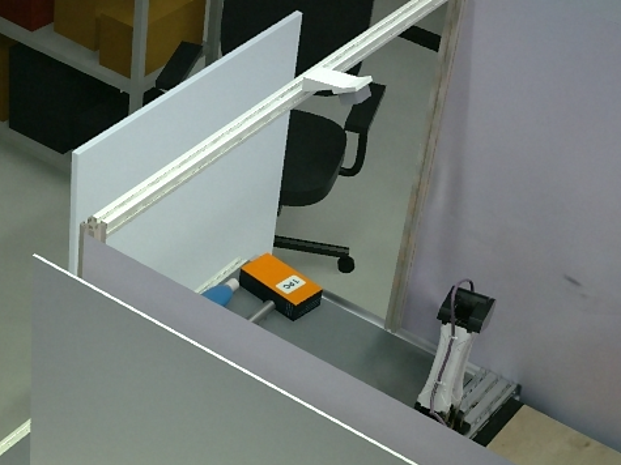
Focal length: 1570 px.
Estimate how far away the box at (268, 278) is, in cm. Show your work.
Physical size ≈ 19.5 cm
Edge pixels: (245, 263), (313, 308)
Size in the image = √((313 - 245)² + (308 - 263)²) = 82 px
Depth = focal length · physical size / size in the image = 1570 · 19.5 / 82 = 373.4 cm
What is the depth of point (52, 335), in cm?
234.3
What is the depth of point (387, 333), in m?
3.697
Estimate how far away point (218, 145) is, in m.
2.572
